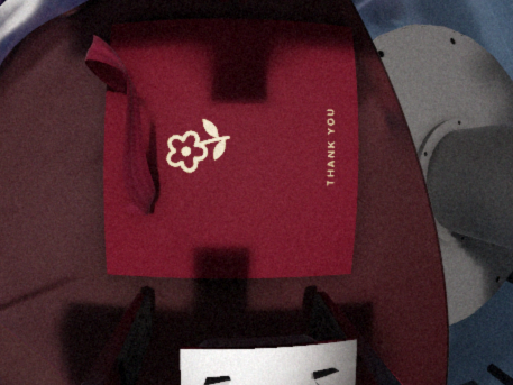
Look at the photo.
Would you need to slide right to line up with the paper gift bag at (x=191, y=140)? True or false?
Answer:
false
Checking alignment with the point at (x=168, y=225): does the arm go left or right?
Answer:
left
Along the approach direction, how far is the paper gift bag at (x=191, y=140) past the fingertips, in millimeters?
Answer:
16mm
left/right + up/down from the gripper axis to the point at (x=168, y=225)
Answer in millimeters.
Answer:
left 32mm, up 44mm
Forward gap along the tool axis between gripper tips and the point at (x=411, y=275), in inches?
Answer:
0.6in
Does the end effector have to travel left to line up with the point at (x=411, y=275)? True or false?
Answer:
false
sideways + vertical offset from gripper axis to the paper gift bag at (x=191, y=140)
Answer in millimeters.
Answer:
left 20mm, up 86mm
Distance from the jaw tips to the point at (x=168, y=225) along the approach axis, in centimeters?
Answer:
1.3cm
